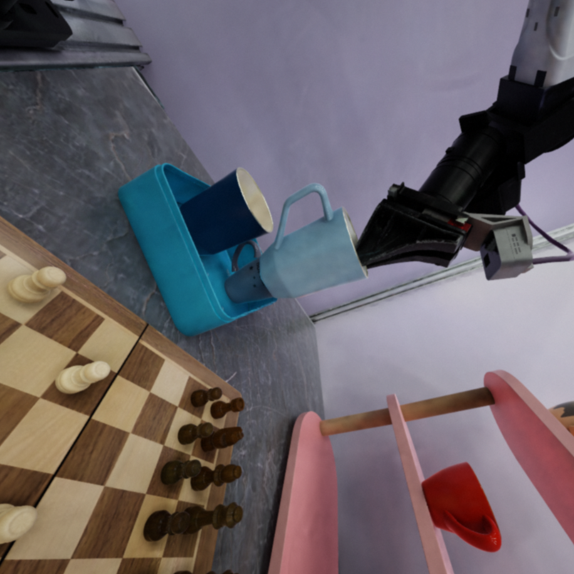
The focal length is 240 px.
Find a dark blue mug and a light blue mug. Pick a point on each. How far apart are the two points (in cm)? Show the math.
Dark blue mug: pixel (229, 217), depth ≈ 28.5 cm
Light blue mug: pixel (338, 264), depth ≈ 24.5 cm
Difference in the image plane ≈ 14.1 cm
Depth difference = 28.5 - 24.5 = 4.0 cm
Total distance = √(difference in the image plane² + depth difference²) = √(14.1² + 4.0²) = 14.7 cm
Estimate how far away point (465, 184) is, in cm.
26.1
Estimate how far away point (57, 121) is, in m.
0.222
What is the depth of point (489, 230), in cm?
23.9
